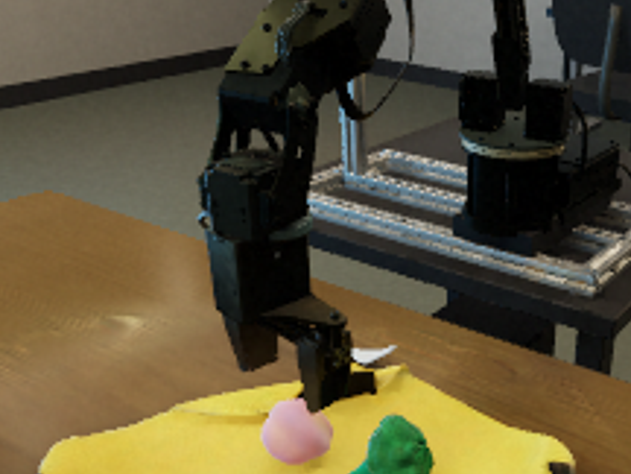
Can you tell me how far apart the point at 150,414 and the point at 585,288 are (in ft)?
1.20

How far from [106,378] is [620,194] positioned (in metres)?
0.60

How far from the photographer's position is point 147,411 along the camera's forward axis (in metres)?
0.58

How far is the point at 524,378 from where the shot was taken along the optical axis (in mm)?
579

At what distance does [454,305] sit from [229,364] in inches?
25.70

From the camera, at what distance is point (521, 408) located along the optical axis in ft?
1.79

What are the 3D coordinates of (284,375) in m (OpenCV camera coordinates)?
(-0.020, 0.104, 0.611)

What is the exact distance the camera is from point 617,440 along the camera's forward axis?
0.50 metres

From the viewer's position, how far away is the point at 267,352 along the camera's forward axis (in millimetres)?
511

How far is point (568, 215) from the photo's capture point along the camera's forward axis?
73.7cm

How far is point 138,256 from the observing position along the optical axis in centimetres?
83.0

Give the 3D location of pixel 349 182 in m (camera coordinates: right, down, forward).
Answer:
(0.045, -0.060, 0.962)

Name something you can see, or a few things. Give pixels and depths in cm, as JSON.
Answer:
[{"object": "pink ball", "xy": [287, 437], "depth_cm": 48.8}, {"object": "green toy broccoli", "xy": [392, 440], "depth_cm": 44.7}]

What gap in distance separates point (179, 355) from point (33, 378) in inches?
3.89

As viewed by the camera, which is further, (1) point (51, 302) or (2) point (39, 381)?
(1) point (51, 302)

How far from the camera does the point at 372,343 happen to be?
0.65 meters

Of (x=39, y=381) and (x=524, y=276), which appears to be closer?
(x=39, y=381)

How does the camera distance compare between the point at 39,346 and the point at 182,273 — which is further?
the point at 182,273
